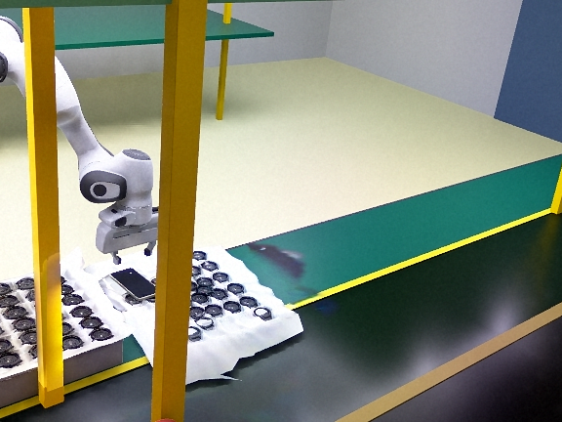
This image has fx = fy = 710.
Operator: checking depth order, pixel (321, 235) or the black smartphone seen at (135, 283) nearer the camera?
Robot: The black smartphone seen at (135, 283).
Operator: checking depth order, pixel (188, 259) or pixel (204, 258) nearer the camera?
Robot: Pixel (188, 259).
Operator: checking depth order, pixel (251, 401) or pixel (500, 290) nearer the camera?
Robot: Pixel (251, 401).
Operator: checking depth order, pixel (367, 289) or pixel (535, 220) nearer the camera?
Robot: Pixel (367, 289).
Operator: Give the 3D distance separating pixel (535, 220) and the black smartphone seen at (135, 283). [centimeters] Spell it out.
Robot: One hundred fifty-three centimetres.
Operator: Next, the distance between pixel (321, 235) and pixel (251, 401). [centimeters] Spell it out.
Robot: Eighty-five centimetres.
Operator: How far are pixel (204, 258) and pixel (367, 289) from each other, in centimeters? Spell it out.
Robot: Forty-eight centimetres.
